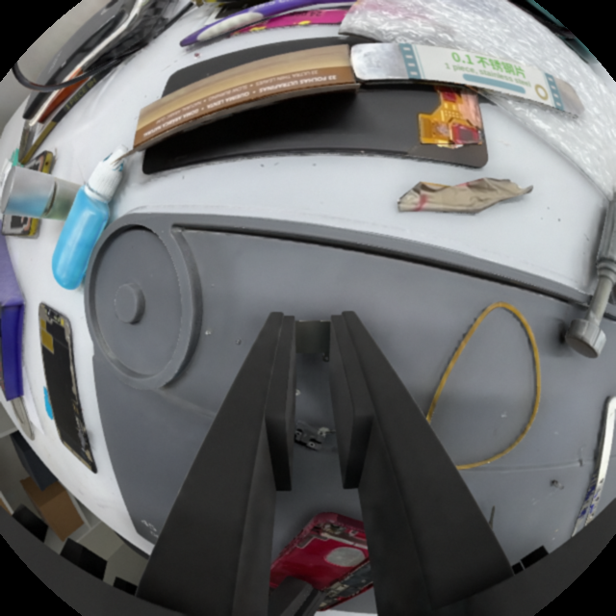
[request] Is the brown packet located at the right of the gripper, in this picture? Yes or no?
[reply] No.
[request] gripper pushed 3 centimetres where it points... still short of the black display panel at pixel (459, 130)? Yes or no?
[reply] No.
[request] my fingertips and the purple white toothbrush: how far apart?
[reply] 17.4 centimetres.
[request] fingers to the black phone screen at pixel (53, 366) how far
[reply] 22.0 centimetres.
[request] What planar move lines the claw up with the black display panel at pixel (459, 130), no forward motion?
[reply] Right by 5.6 centimetres, up by 7.7 centimetres.
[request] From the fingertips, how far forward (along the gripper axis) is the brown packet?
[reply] 3.9 centimetres.
